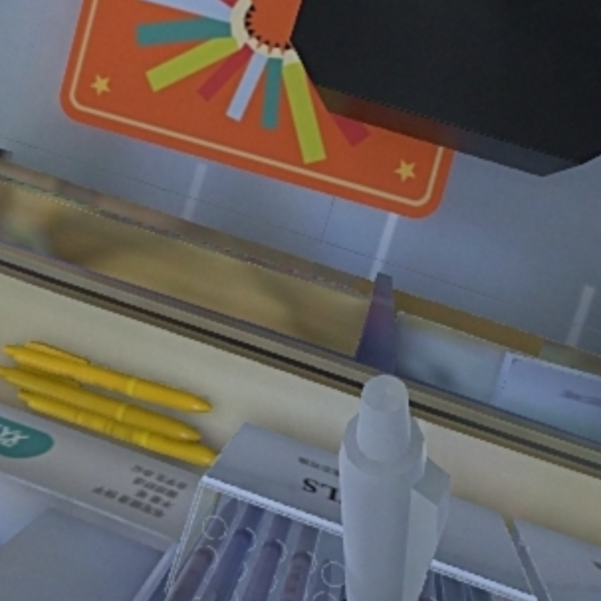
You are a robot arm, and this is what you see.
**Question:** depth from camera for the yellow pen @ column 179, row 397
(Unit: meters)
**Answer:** 0.317 m.

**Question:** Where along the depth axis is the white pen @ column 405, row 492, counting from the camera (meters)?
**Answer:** 0.064 m.

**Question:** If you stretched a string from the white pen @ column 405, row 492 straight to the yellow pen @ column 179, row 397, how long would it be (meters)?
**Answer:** 0.268 m.

